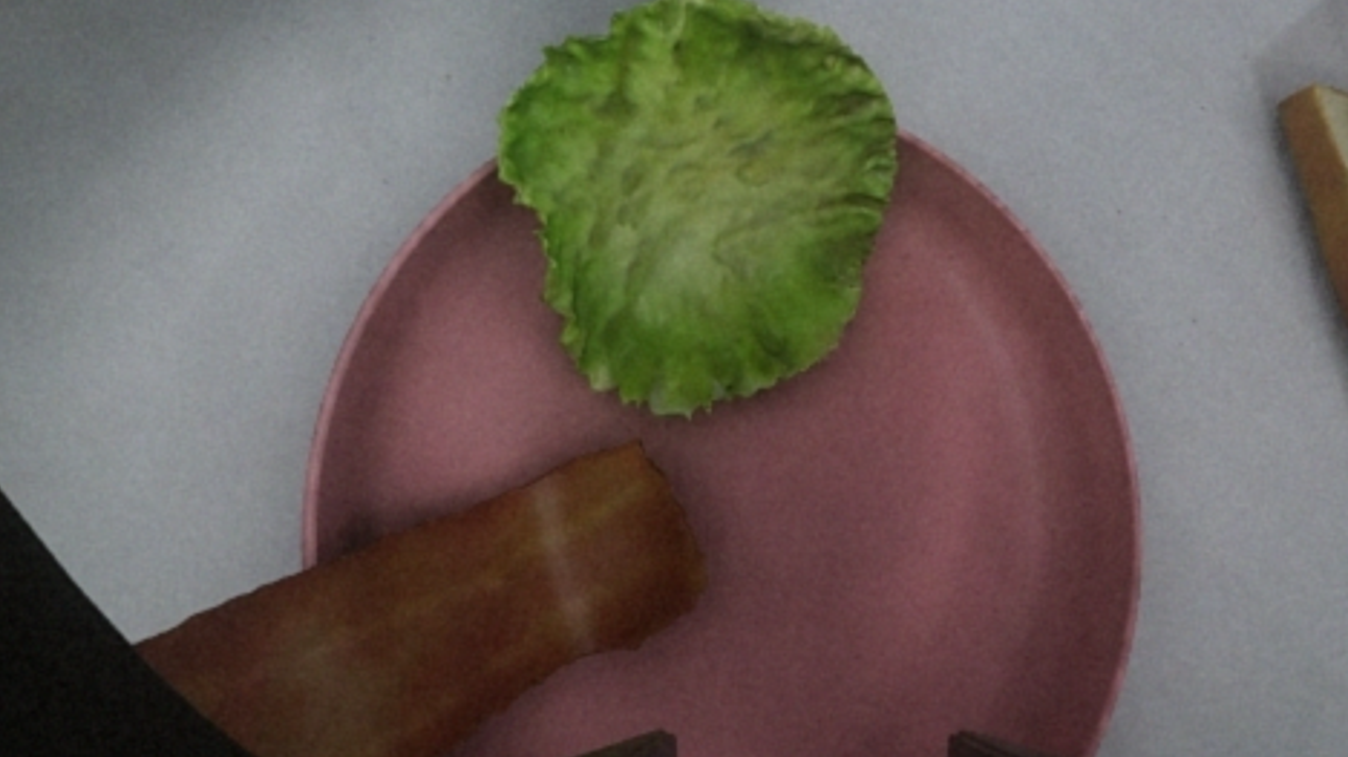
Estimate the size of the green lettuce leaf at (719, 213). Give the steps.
Real size: about 10.4 cm
Edges: (617, 9), (798, 370)
Size in pixels = sqrt((798 - 617)^2 + (370 - 9)^2) = 404 px
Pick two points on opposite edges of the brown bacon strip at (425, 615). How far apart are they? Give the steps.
Real size: about 4.5 cm
Edges: (390, 532), (475, 730)
Size in pixels = sqrt((475 - 390)^2 + (730 - 532)^2) = 215 px
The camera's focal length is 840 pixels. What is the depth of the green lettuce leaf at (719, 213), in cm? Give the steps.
Distance from the camera = focal length * real size / size in pixels = 840 * 10.4 / 404 = 21.6 cm
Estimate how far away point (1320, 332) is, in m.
0.327
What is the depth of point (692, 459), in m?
0.225
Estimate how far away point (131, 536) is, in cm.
18.4
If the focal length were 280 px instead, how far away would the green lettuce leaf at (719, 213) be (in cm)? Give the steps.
Distance from the camera = focal length * real size / size in pixels = 280 * 10.4 / 404 = 7.2 cm
